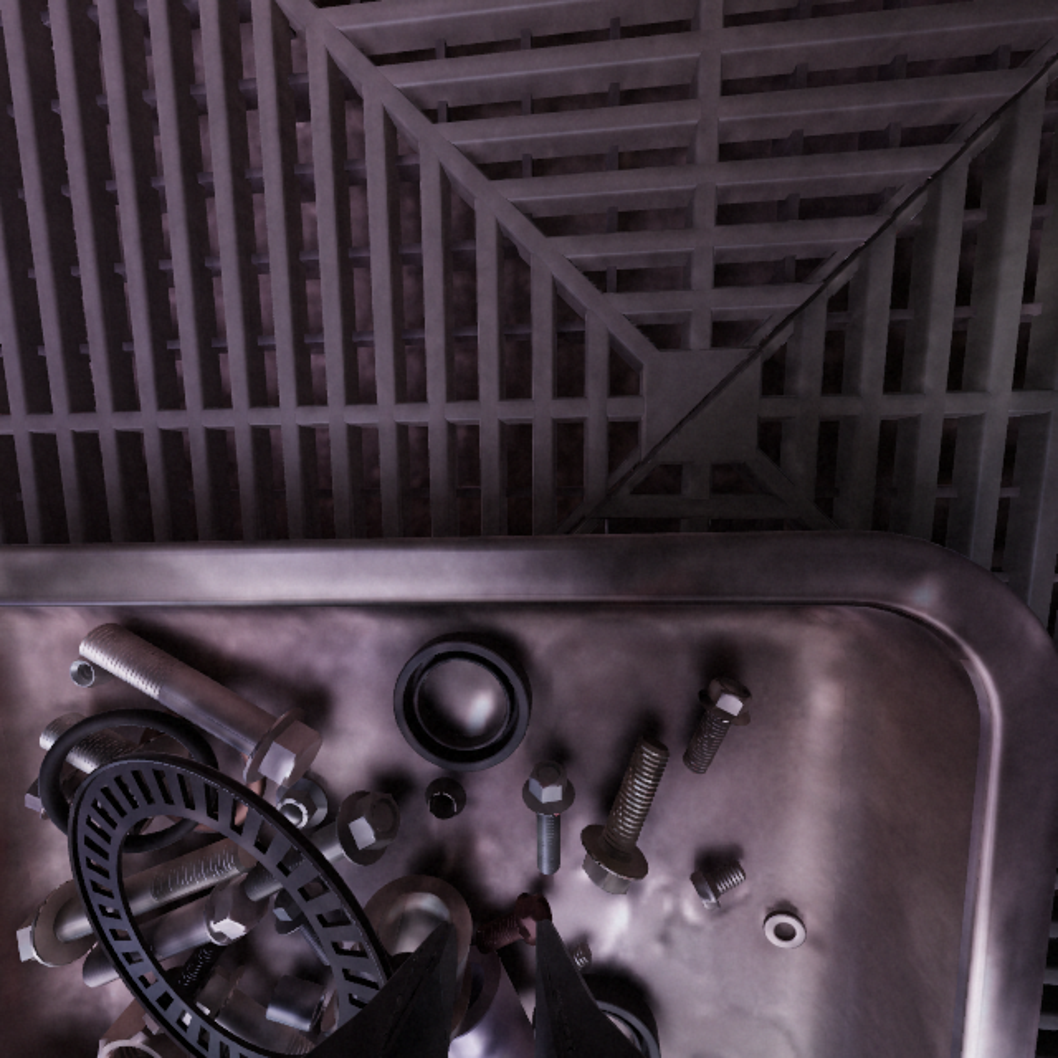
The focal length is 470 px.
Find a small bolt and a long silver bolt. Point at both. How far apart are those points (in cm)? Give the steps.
Small bolt: pixel (544, 777), depth ~ 11.3 cm
Long silver bolt: pixel (276, 754), depth ~ 11.2 cm
Difference in the image plane ~ 6.3 cm
Depth difference = 11.3 - 11.2 = 0.1 cm
Total distance = sqrt(difference in the image plane**2 + depth difference**2) = sqrt(6.3**2 + 0.1**2) = 6.3 cm
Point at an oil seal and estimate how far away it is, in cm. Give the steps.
Position in the image: (417, 714)
Edge pixels: (462, 631), (462, 772)
Size in pixels = 772 - 631 = 141 px
True size ~ 3.5 cm
Distance from the camera = focal length * true size / size in pixels = 470 * 3.5 / 141 = 11.7 cm
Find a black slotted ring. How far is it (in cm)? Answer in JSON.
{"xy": [88, 870], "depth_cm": 11.8}
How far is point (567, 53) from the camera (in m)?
0.103
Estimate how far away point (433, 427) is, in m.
0.117
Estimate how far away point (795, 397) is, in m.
0.108
